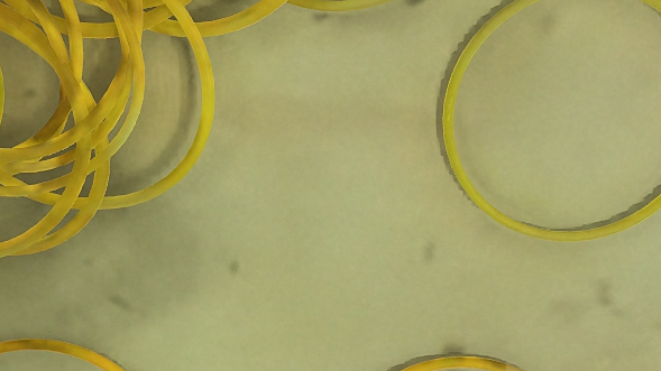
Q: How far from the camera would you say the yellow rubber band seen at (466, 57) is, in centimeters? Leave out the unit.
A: 15.2
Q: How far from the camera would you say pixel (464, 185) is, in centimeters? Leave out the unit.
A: 16.0
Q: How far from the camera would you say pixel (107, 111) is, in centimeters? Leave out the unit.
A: 15.2
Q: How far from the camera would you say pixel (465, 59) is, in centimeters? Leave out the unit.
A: 15.2
